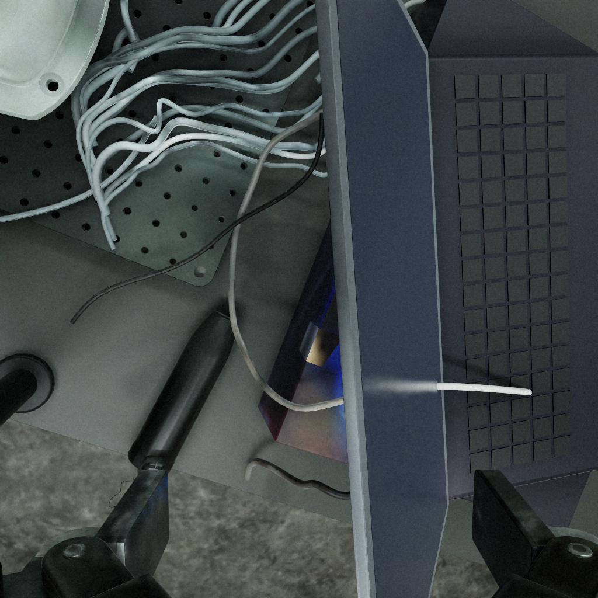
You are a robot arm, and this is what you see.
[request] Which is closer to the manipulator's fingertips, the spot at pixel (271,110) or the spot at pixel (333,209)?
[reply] The spot at pixel (333,209).
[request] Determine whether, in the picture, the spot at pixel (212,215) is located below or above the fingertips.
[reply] Above.
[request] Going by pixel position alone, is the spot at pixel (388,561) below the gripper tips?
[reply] Yes.
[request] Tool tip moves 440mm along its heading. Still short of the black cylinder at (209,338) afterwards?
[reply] No.
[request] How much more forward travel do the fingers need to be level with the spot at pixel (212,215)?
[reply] Around 323mm.
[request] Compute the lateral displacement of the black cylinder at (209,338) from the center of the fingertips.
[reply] 83mm to the left.
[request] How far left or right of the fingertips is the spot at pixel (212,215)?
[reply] 81mm to the left.
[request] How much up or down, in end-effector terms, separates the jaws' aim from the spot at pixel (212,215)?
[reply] 93mm up.
